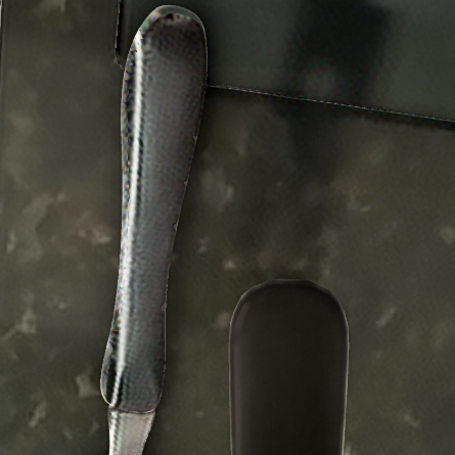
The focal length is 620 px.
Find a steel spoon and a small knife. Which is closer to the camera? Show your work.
Steel spoon: pixel (135, 372), depth ≈ 17.2 cm
Small knife: pixel (276, 431), depth ≈ 9.5 cm
Comparison: 9.5 < 17.2
Closer to the camera: small knife
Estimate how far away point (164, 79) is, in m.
0.160
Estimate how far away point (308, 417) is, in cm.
9.5
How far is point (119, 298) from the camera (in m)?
0.169
